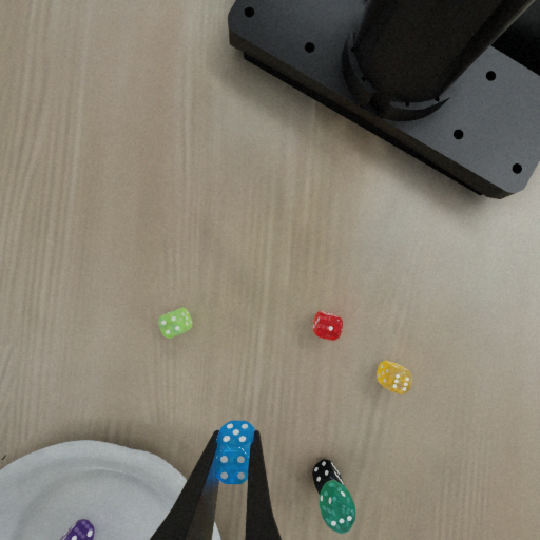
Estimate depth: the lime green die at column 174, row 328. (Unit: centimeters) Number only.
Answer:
11.9
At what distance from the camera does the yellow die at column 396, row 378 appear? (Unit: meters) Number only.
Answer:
0.121
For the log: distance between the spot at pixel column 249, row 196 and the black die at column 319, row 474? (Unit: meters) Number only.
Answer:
0.178
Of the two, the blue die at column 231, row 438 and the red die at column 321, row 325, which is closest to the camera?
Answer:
blue die
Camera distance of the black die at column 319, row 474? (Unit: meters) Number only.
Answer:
0.126
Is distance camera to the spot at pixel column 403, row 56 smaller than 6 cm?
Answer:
no
